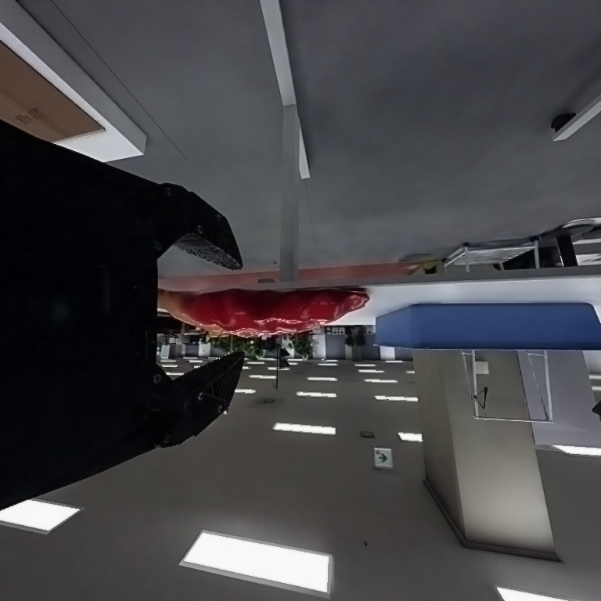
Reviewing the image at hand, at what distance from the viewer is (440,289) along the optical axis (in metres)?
0.234

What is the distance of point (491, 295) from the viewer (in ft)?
0.871

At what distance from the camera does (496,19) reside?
534mm

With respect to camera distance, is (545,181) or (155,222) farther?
(545,181)

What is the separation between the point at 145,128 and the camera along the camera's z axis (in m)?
0.805

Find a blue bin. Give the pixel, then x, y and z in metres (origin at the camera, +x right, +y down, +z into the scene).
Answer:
(464, 330), at (0.247, 0.045, 0.299)

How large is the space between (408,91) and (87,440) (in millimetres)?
1088

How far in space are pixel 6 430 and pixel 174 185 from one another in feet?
0.340

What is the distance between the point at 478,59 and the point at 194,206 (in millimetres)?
1048

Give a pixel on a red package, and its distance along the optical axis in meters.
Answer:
(245,317), 0.199 meters

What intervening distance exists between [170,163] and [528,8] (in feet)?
4.311

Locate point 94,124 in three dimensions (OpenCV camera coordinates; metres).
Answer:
(-0.717, -0.614, 0.688)

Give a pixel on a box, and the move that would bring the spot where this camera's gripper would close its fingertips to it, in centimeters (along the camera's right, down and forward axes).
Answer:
(111, 146), offset (-68.9, -61.6, 57.5)

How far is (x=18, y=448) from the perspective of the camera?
41mm

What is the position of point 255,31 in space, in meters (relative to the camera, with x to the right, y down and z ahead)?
(-0.126, -0.750, 0.552)

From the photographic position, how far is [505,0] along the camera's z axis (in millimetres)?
504

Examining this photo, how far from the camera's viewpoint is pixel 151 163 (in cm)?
96.4

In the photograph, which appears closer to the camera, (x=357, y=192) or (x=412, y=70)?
(x=412, y=70)

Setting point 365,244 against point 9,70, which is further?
point 365,244

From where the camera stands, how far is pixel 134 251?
0.066 meters
